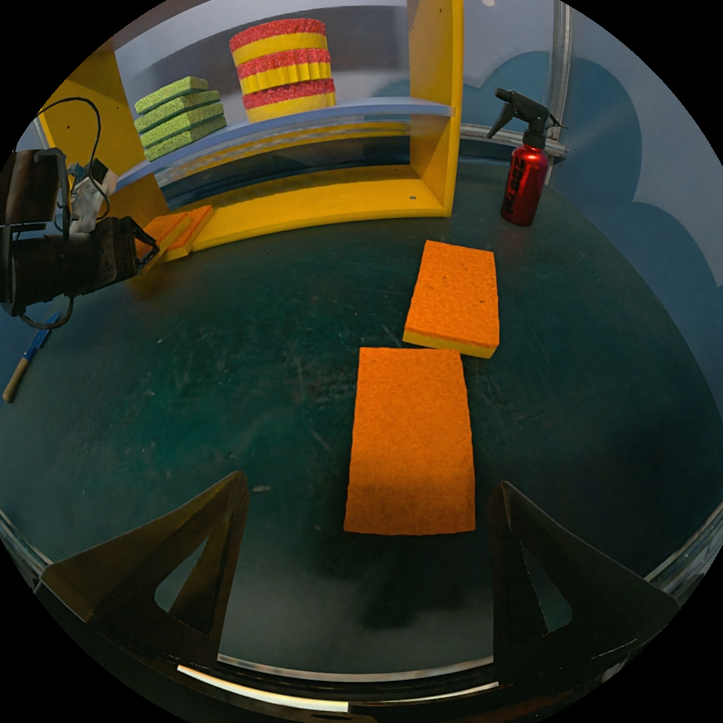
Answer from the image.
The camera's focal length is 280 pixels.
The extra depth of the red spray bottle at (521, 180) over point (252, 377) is 50 millimetres.
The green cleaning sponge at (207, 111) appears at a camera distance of 206 millimetres.
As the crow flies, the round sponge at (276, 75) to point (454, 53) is 175 millimetres.
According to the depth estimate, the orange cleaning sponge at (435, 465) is 137 millimetres from the camera.
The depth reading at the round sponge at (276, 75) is 156 millimetres.
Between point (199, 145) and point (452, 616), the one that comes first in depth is point (452, 616).
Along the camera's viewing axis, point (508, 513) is 76 millimetres out.
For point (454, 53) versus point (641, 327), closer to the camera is point (454, 53).
